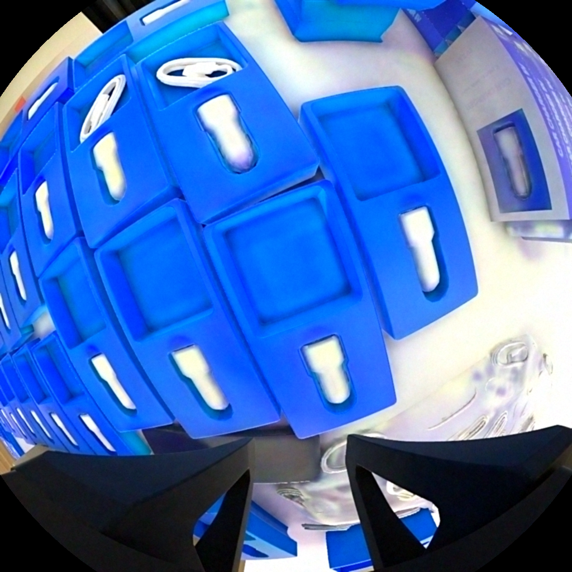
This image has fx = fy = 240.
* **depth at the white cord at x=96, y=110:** 11.6 centimetres
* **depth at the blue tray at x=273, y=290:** 15.3 centimetres
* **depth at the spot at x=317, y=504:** 18.0 centimetres
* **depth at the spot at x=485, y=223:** 14.7 centimetres
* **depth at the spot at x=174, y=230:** 14.6 centimetres
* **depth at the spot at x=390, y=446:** 4.5 centimetres
